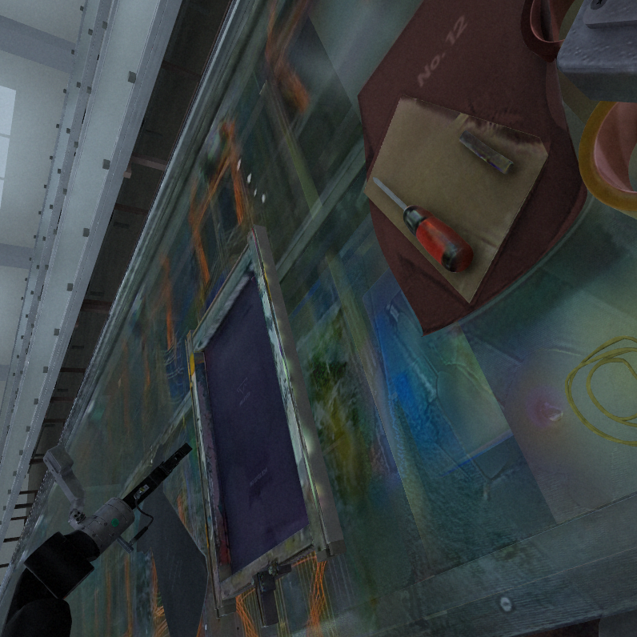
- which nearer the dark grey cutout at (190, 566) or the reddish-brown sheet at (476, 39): The reddish-brown sheet.
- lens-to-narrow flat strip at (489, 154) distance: 48.1 cm.
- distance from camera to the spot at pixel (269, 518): 80.3 cm.
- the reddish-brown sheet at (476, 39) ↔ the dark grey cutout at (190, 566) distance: 109.2 cm.
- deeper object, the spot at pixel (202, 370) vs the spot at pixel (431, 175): The spot at pixel (202, 370).
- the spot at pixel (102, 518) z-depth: 83.0 cm.
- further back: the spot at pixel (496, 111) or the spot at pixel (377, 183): The spot at pixel (377, 183).
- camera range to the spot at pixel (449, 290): 52.7 cm.
